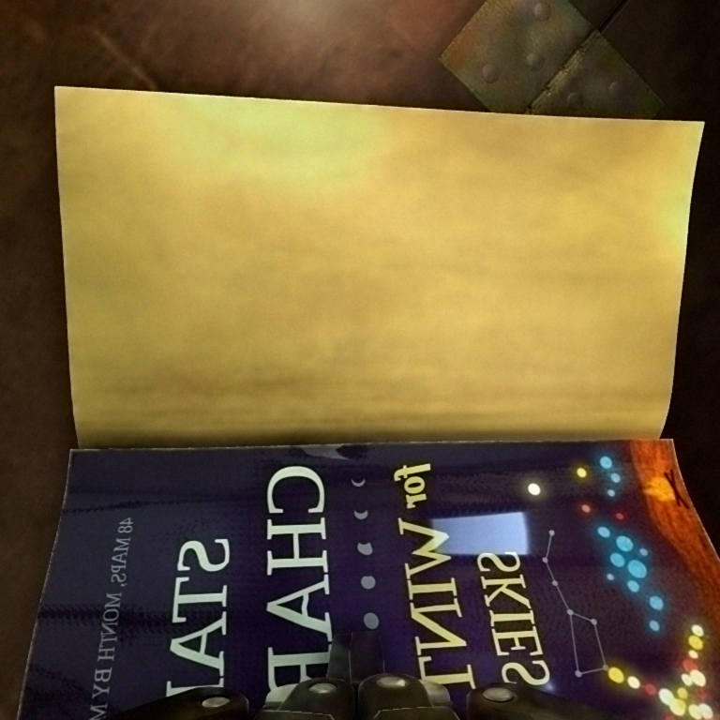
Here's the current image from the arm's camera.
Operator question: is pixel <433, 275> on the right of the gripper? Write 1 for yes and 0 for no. 1
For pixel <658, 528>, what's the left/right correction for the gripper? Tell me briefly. Approximately 3.6 in right.
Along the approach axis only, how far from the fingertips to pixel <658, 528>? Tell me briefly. Still 1.5 in.
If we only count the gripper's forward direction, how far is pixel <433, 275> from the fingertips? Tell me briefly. Something like 1.1 in.
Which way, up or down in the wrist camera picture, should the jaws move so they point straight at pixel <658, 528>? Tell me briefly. Nudge it up.
